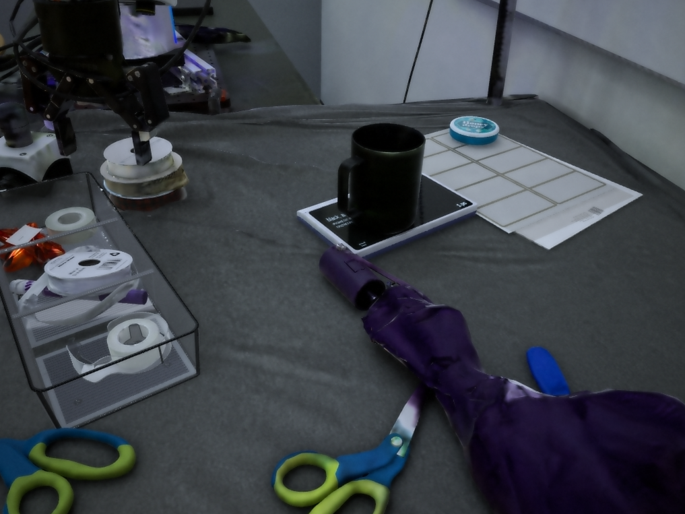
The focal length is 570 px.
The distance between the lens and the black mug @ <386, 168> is 60.6 centimeters.
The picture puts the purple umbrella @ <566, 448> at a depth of 36.5 centimeters.
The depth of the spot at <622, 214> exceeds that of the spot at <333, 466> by 32.6 centimeters.
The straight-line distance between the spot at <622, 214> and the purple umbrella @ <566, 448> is 47.4 centimeters.
